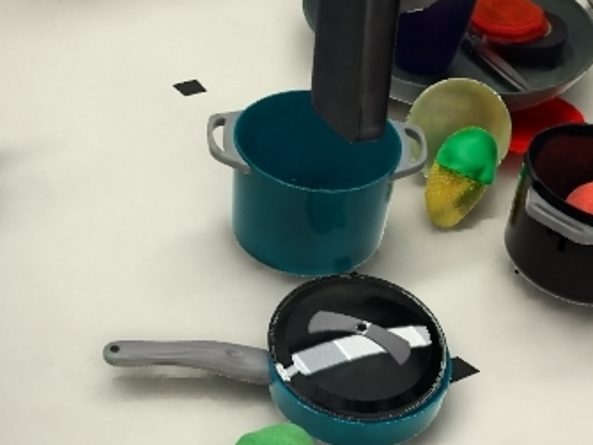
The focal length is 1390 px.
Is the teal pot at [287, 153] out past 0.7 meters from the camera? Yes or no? yes
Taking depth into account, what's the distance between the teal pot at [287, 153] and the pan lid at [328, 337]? 0.20 meters
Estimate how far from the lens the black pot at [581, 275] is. 0.91 meters
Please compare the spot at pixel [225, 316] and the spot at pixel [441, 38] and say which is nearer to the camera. the spot at pixel [225, 316]
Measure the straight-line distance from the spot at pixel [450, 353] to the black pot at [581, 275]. 0.10 meters
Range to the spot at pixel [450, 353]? 0.90 meters
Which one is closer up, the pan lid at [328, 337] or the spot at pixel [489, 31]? the pan lid at [328, 337]
